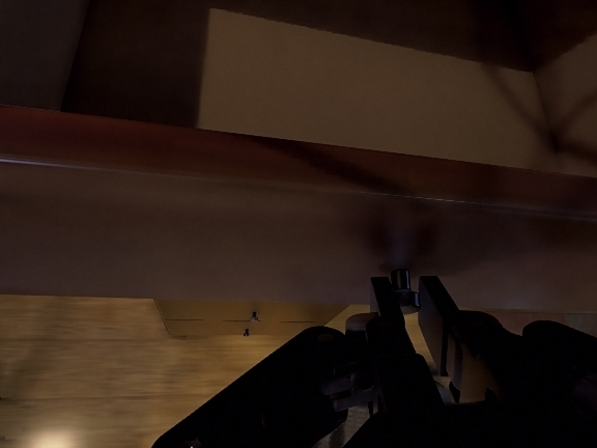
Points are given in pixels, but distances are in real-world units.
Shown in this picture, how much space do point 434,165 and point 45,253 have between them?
0.434 ft

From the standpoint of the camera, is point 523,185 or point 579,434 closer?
point 579,434

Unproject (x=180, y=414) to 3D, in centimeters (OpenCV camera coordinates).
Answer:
(-28.7, 47.0, 105.2)

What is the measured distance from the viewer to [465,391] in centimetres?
11.0

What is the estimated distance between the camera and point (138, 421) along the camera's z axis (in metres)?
1.030

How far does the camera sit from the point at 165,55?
0.254 metres

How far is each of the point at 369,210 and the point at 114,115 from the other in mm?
169

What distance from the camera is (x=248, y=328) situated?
3.238 ft

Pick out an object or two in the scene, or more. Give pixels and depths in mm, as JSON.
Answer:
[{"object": "cabinet bottom drawer", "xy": [178, 328], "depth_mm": 971}]

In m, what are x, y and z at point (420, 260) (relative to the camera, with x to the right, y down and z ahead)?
(0.048, 0.014, 0.161)

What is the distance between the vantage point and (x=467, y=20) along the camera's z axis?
331 millimetres

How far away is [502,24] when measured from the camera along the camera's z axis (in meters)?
0.339

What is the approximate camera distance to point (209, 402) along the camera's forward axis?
0.305ft

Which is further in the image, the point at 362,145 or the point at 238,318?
the point at 238,318

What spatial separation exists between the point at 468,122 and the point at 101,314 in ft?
3.543

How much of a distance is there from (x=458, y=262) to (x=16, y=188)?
0.479 feet

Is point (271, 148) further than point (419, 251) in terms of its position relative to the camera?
No

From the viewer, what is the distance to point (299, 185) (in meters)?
0.110
